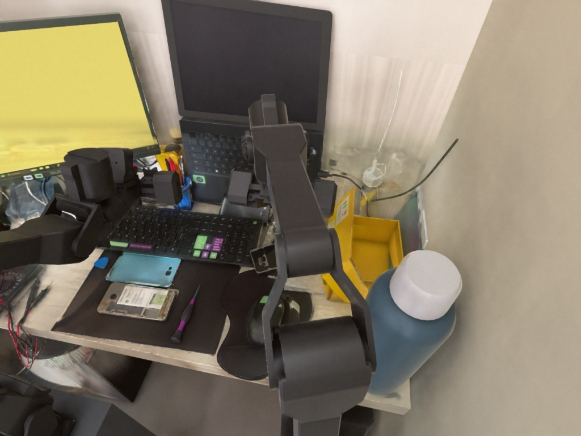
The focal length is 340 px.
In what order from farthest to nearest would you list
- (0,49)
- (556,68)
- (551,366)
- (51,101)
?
(51,101) > (0,49) > (556,68) > (551,366)

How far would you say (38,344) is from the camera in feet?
3.205

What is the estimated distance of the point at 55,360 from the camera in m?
0.895

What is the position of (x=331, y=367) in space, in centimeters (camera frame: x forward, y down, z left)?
(24.2, 10.7, -2.9)

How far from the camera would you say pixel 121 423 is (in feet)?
2.022

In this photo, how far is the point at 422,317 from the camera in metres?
0.402

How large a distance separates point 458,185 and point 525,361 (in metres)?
0.290

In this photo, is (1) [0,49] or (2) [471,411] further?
(1) [0,49]

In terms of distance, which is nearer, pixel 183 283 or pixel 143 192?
pixel 143 192

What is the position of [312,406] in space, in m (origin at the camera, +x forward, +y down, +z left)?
(0.262, 0.146, -0.017)

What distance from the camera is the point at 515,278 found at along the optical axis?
0.330 metres

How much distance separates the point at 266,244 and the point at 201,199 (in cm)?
23.2

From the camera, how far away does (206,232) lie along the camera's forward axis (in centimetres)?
79.3

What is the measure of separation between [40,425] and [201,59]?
0.633m

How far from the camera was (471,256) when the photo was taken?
43.6 centimetres

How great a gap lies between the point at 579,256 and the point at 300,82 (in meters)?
0.513

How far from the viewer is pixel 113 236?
78.7 centimetres
